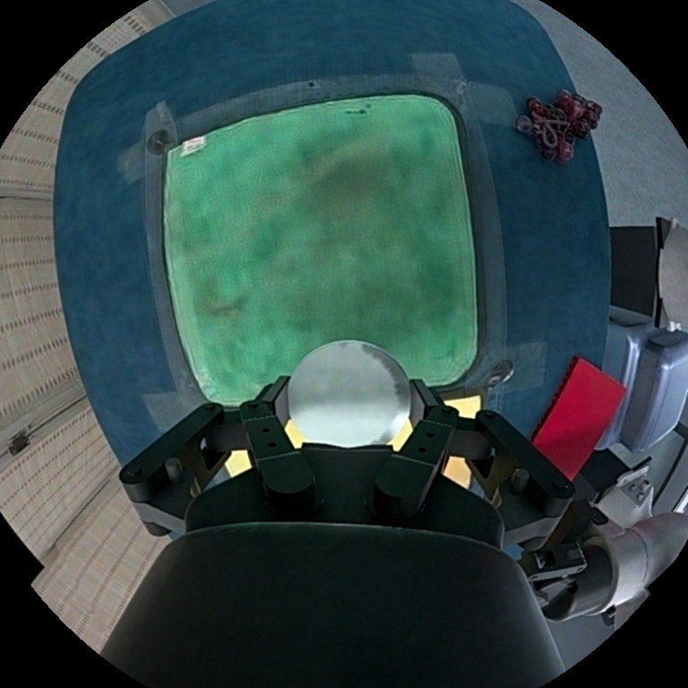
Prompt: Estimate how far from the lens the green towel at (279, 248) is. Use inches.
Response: 8.4 in

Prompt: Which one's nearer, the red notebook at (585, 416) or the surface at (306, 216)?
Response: the surface at (306, 216)

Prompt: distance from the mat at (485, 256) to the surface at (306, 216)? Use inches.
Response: 6.2 in

